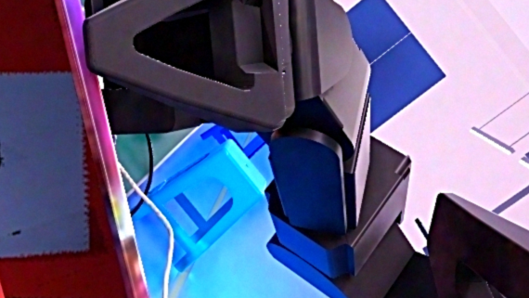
What's the distance from the claw tips to the white cable seen at (155, 209), in centimeters? Digits only. 30.6
What's the left-right separation from the fingertips to the spot at (318, 102), in centimeters? Digits only. Use signs: + is right. +6.1
what depth is the spot at (318, 102) at
In centimeters, please. Digits only. 32.9
